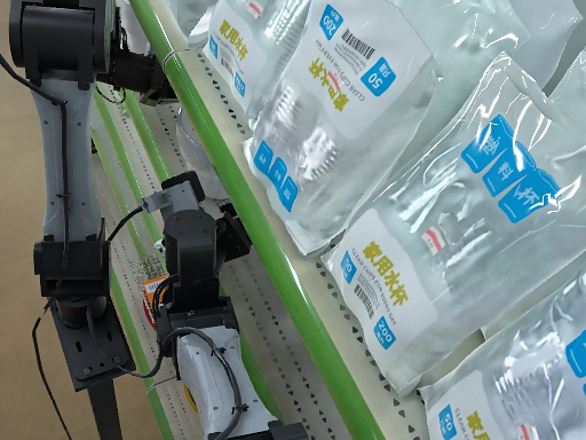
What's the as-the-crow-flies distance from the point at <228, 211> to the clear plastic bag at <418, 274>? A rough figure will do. I get 36 centimetres.
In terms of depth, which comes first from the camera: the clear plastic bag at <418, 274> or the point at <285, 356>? the clear plastic bag at <418, 274>
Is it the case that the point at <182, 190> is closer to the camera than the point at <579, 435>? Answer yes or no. no
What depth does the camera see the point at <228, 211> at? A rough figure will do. Depth: 78 centimetres.
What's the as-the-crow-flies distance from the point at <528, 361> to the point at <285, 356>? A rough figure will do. It's about 48 centimetres.
